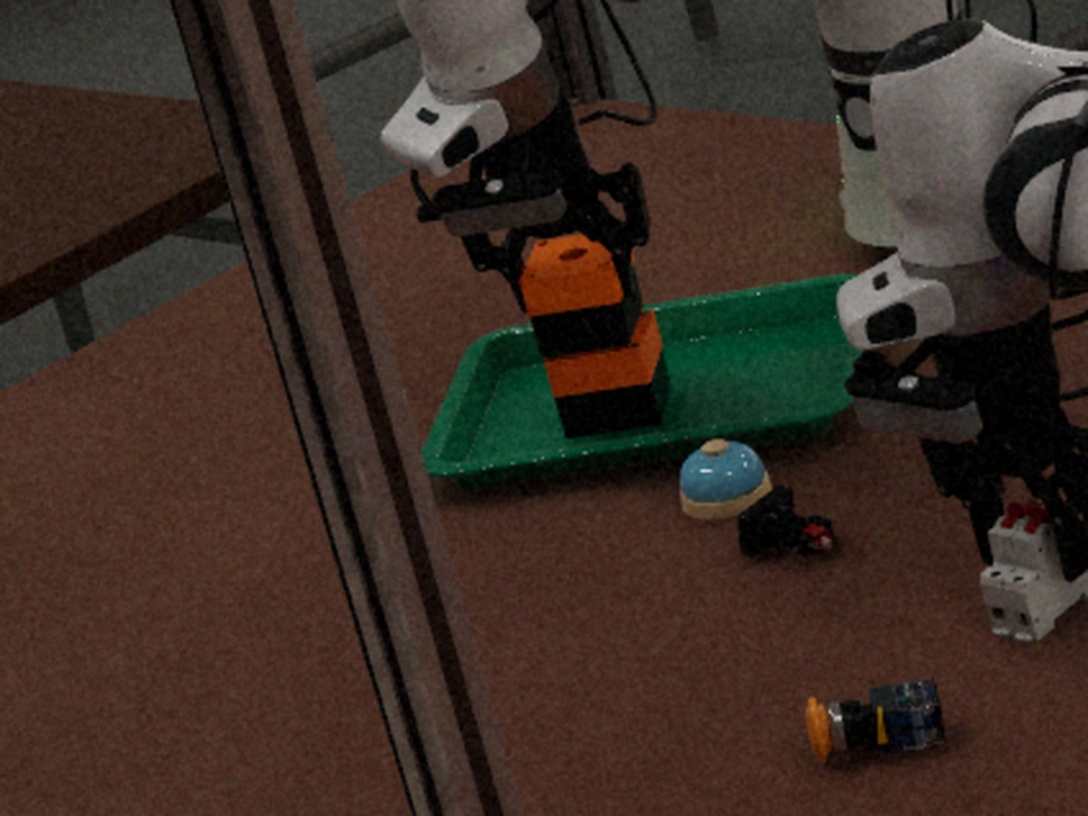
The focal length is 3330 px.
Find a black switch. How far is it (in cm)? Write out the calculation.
Location: (763, 522)
Endpoints: (737, 520), (830, 520)
Size in the image = 830 - 737 = 93 px
Actual size ≈ 6.4 cm
Distance = focal length × actual size / size in the image = 3330 × 6.4 / 93 = 229.2 cm
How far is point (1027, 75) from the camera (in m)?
1.96
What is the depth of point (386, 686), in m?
1.68
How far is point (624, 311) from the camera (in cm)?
248.9
